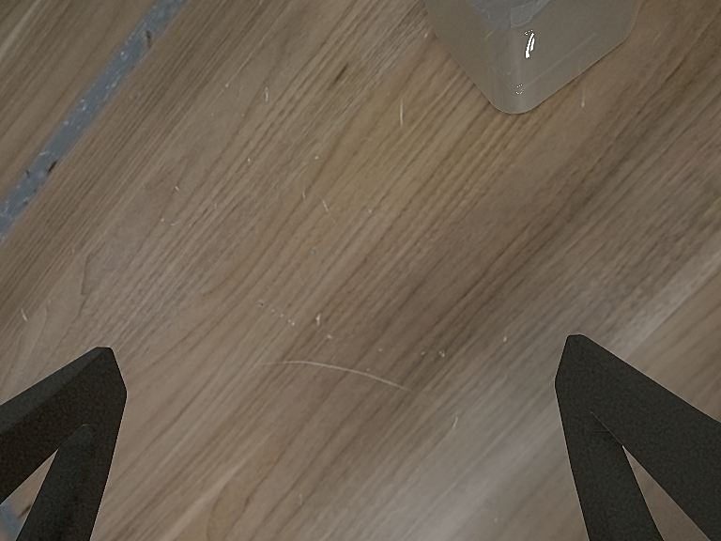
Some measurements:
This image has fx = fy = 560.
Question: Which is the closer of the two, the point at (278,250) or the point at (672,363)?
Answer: The point at (672,363)

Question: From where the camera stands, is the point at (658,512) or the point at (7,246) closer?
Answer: The point at (658,512)

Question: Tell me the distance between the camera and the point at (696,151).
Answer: 27.6 centimetres

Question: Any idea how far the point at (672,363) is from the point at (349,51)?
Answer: 24.6 centimetres

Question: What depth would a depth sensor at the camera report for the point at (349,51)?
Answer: 33.6 centimetres

